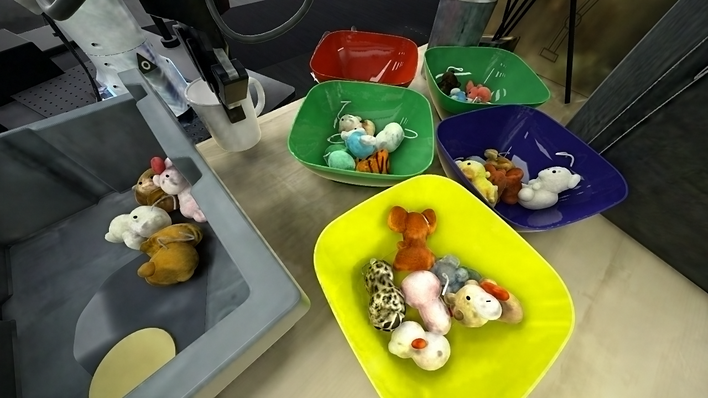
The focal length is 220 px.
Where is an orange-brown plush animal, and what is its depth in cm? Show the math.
Position in the image: (414, 243)
Endpoints: (409, 271), (412, 211)
Size in pixels = √((412 − 409)² + (271 − 211)²) = 60 px
Actual size ≈ 6.8 cm
Depth = focal length × actual size / size in pixels = 220 × 6.8 / 60 = 24.9 cm
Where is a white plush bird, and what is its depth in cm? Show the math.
Position in the image: (405, 346)
Endpoints: (413, 359), (427, 331)
Size in pixels = √((427 − 413)² + (359 − 331)²) = 31 px
Actual size ≈ 2.9 cm
Depth = focal length × actual size / size in pixels = 220 × 2.9 / 31 = 20.6 cm
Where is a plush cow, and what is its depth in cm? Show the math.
Position in the image: (473, 310)
Endpoints: (481, 278), (485, 322)
Size in pixels = √((485 − 481)² + (322 − 278)²) = 44 px
Actual size ≈ 4.5 cm
Depth = focal length × actual size / size in pixels = 220 × 4.5 / 44 = 22.5 cm
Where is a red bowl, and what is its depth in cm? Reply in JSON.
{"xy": [360, 61], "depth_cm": 51.3}
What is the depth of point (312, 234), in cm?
31.2
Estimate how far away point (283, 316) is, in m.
0.106
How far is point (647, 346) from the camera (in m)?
0.250
